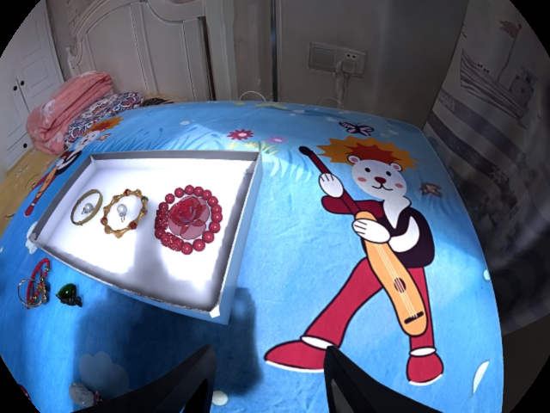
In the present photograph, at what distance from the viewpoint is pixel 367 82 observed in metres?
0.574

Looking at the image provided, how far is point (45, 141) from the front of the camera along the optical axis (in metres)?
0.620

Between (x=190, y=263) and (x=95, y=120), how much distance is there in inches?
30.89

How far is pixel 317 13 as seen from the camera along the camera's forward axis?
0.465 metres

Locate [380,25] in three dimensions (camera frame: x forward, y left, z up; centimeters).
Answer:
(41.9, -30.9, 53.1)

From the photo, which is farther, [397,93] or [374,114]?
[374,114]

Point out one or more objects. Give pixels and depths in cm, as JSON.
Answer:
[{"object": "dark red bead bracelet", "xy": [171, 237], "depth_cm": 18.4}, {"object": "gold bracelet", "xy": [114, 199], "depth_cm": 22.5}, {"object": "green pendant", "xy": [68, 291], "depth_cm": 13.9}, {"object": "gold bangle", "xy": [86, 219], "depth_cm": 20.5}, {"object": "red rose", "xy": [192, 218], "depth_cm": 20.6}]

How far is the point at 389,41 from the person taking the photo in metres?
0.445

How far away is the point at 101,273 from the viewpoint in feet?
0.544

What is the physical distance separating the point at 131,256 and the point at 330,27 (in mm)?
745

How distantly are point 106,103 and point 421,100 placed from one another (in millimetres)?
1221

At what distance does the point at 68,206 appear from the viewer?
226mm

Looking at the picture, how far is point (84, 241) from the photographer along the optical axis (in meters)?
0.189

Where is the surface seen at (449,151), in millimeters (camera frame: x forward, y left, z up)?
(313, -341, 108)

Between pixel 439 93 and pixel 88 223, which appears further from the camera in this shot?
pixel 439 93

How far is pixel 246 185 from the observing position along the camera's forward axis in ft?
0.806

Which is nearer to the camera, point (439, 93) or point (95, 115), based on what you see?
point (439, 93)

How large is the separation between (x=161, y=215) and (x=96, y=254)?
97 millimetres
